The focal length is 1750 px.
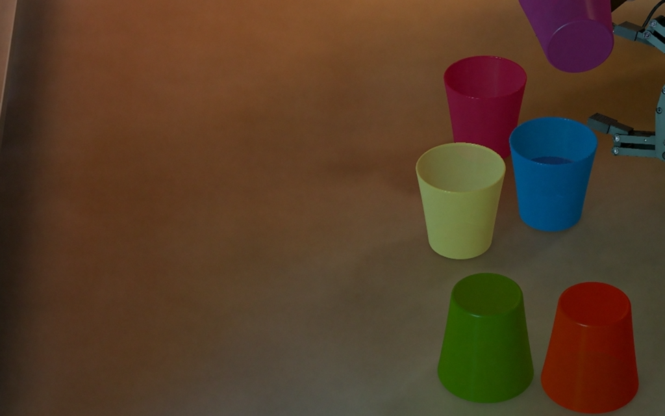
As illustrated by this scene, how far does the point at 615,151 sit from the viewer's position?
4.474 ft

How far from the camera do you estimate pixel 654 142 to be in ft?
4.415

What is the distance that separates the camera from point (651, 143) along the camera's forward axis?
134.7 cm

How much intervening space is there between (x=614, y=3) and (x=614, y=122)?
8.74 inches

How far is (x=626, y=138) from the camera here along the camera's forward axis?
4.451 feet

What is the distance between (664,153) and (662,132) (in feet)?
0.056

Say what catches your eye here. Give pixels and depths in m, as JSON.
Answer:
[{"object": "green plastic cup", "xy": [498, 338], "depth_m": 1.361}, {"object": "blue plastic cup", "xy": [539, 169], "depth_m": 1.524}, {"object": "yellow plastic cup", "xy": [458, 190], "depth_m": 1.572}, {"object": "orange plastic cup", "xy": [581, 343], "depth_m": 1.347}]

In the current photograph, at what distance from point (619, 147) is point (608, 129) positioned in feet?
0.055

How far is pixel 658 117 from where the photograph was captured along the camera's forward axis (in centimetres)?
133.5

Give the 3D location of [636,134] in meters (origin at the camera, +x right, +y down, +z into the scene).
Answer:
(0.236, -0.057, 1.358)

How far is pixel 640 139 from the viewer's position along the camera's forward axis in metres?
1.351

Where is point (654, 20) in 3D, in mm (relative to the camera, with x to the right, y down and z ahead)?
(243, -142, 1320)

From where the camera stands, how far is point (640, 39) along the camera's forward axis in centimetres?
133.2

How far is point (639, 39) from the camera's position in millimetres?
1333
